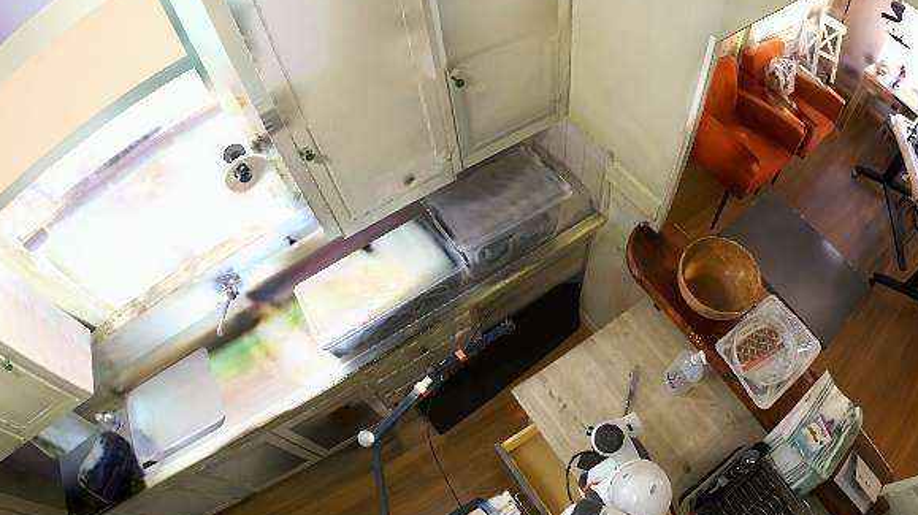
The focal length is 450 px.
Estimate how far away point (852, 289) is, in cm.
172.5
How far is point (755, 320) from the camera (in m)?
1.199
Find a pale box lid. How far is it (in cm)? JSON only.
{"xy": [352, 293], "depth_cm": 151.2}
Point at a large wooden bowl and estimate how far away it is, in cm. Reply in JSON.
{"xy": [720, 281], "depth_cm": 132.4}
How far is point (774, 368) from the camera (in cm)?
112.8
